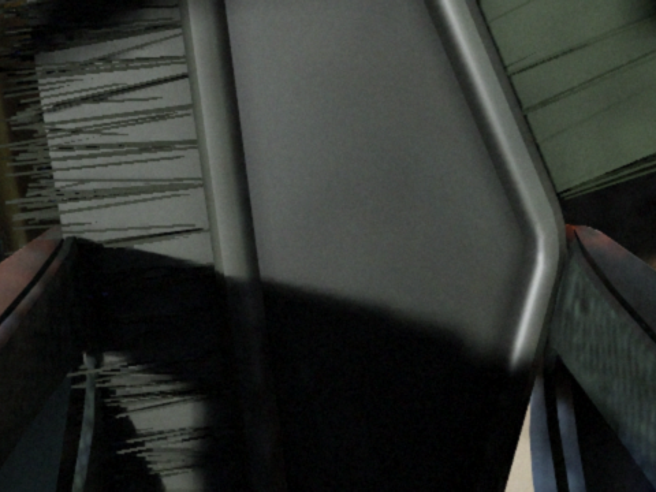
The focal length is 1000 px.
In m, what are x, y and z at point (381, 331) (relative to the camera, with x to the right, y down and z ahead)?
(0.005, 0.008, 0.093)

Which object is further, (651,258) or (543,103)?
(651,258)

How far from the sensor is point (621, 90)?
0.089m

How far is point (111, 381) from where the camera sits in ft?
0.313

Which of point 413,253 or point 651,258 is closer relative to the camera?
point 413,253

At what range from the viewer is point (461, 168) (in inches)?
3.56

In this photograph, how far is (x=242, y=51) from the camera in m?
0.088

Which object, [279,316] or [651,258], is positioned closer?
[279,316]

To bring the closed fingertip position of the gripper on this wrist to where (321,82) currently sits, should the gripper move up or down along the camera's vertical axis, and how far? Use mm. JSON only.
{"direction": "up", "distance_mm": 18}

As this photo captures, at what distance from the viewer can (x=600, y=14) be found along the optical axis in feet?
0.286

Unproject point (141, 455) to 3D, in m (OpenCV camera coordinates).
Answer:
(-0.018, 0.020, 0.095)

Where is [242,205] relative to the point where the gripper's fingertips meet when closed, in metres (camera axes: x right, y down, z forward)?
(-0.006, -0.007, -0.009)

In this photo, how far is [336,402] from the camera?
9.5 cm

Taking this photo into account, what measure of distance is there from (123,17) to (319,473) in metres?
0.046

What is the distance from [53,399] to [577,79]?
5.6cm

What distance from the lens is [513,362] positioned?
93 mm

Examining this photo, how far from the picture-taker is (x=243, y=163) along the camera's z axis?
0.296ft

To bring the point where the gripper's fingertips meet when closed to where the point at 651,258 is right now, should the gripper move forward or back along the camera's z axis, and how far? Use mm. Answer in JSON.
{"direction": "forward", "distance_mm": 125}

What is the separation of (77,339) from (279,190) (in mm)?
22

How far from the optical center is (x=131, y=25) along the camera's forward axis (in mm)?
89

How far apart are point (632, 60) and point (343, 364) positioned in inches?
1.47

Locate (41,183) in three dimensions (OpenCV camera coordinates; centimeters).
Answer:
(-2.6, -0.6, 9.2)

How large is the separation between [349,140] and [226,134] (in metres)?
0.011

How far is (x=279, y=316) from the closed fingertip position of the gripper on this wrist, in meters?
0.008
